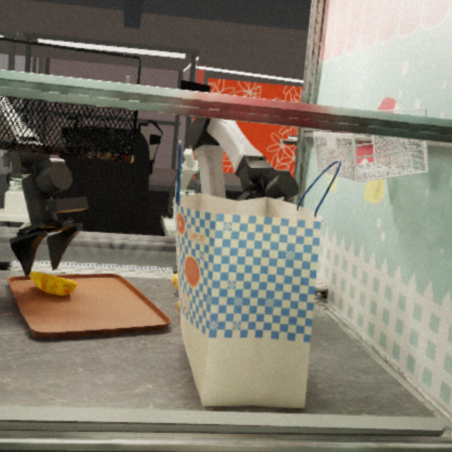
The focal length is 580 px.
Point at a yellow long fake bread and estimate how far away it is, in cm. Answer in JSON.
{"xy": [57, 285], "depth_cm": 123.4}
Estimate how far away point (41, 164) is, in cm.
124.4
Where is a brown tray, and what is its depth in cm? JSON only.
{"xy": [60, 315], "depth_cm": 112.9}
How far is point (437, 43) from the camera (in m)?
1.093
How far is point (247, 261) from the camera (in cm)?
80.7
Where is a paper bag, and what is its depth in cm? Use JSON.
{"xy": [250, 306], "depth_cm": 81.6}
